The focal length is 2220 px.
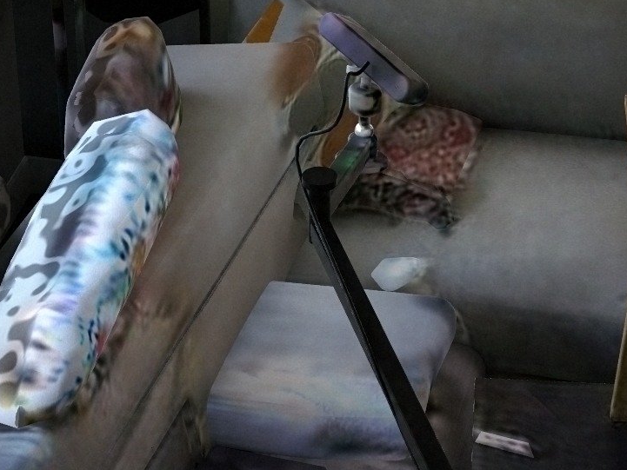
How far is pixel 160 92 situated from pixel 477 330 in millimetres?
647

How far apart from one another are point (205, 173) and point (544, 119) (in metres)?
0.854

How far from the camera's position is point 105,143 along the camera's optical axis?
3.152 meters

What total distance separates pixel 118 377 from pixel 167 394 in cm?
16.3

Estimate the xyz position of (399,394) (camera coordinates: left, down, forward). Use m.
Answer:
(-0.083, 0.154, 2.136)

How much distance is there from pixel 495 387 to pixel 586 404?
5.54 inches

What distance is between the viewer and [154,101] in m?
3.342

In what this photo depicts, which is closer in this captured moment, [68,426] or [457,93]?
[68,426]

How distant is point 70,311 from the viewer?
9.478 feet

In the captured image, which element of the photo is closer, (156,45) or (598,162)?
(156,45)

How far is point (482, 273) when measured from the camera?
358.0cm

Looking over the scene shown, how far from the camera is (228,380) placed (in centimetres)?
331.8

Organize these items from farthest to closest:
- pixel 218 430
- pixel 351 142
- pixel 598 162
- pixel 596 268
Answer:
pixel 598 162, pixel 596 268, pixel 218 430, pixel 351 142

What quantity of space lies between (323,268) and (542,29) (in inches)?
25.66

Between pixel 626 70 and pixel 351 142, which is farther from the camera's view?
pixel 626 70

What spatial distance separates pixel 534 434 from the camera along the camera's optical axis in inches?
128.94

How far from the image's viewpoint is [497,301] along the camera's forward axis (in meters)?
3.536

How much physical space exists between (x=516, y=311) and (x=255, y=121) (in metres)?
0.515

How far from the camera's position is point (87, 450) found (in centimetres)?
292.8

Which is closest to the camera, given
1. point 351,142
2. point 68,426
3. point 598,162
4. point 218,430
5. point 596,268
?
point 351,142

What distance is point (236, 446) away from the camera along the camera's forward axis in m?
3.309

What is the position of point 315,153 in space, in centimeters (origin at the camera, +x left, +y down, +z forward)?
(-0.3, -13.6, 368.5)

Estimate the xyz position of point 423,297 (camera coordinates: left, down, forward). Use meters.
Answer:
(-0.171, 0.098, 3.460)
